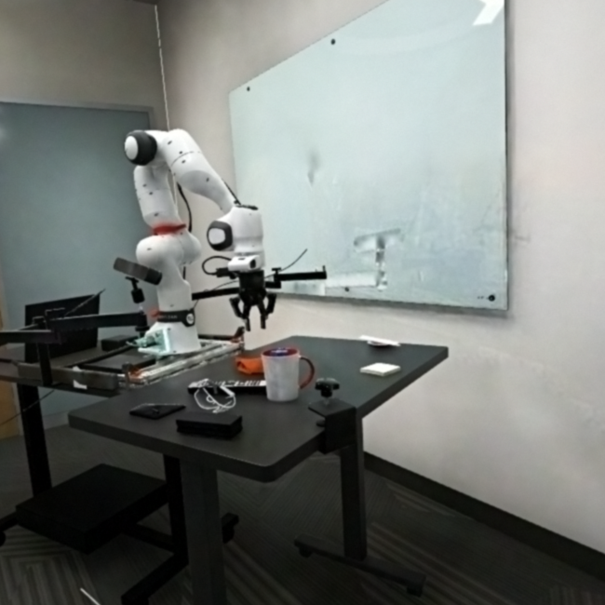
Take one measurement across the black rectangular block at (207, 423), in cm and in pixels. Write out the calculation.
Physical size ≈ 13.6 cm
Edge pixels: (175, 421), (242, 427)
Size in the image = sqrt((242 - 175)^2 + (427 - 421)^2) = 67 px
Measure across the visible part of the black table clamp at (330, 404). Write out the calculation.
Physical size ≈ 14.3 cm
Edge pixels: (324, 377), (342, 448)
Size in the image = sqrt((342 - 324)^2 + (448 - 377)^2) = 73 px
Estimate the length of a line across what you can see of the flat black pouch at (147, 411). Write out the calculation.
Physical size ≈ 10.8 cm
Edge pixels: (129, 411), (176, 411)
Size in the image = 176 - 129 = 47 px
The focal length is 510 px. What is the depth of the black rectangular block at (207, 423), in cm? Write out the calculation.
Depth = focal length * physical size / size in the image = 510 * 13.6 / 67 = 103.5 cm
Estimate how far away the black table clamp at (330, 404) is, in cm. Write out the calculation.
Depth = focal length * physical size / size in the image = 510 * 14.3 / 73 = 99.9 cm
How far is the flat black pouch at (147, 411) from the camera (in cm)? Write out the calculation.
Depth = focal length * physical size / size in the image = 510 * 10.8 / 47 = 117.2 cm
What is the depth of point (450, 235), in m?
1.966
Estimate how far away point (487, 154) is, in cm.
179.3
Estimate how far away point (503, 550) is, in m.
1.906
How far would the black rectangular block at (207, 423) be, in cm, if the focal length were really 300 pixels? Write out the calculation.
Depth = focal length * physical size / size in the image = 300 * 13.6 / 67 = 60.9 cm
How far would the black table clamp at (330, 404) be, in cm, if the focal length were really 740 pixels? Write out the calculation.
Depth = focal length * physical size / size in the image = 740 * 14.3 / 73 = 145.0 cm
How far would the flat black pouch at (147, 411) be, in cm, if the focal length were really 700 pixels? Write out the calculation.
Depth = focal length * physical size / size in the image = 700 * 10.8 / 47 = 160.9 cm
